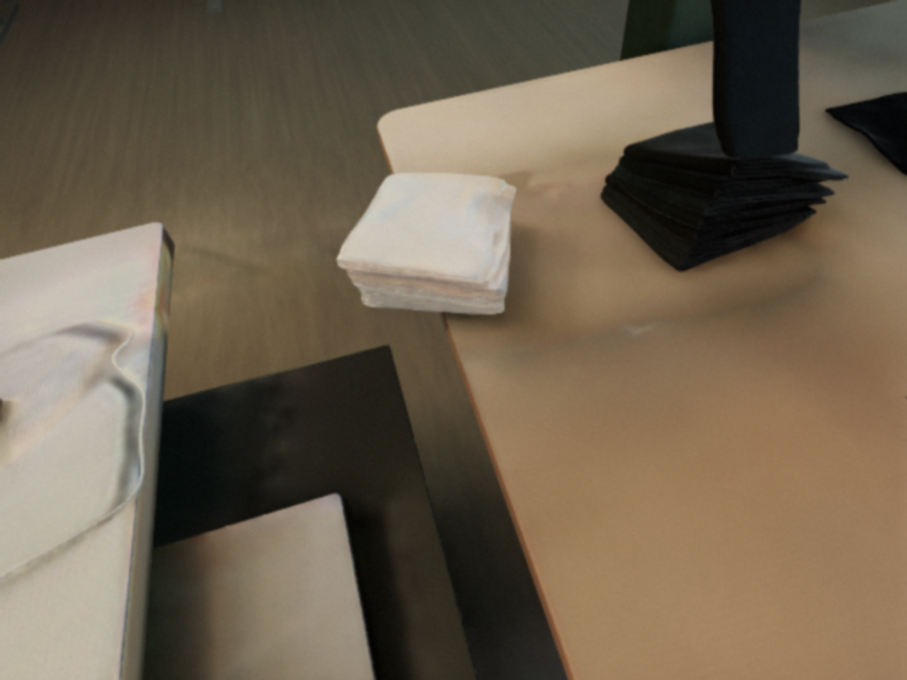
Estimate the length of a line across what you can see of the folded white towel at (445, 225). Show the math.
Real span ≈ 14.9 cm
Edges: (361, 217), (507, 232)
Apparent span = √((507 − 361)² + (232 − 217)²) = 147 px
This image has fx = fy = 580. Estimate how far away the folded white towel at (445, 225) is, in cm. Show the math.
Distance = focal length × real span ÷ apparent span = 580 × 14.9 ÷ 147 = 58.8 cm
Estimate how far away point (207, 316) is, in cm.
168.2
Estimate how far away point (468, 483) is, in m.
1.301
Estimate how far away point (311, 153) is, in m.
2.162
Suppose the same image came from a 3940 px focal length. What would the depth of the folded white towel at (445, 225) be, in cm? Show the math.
Distance = focal length × real span ÷ apparent span = 3940 × 14.9 ÷ 147 = 399.4 cm
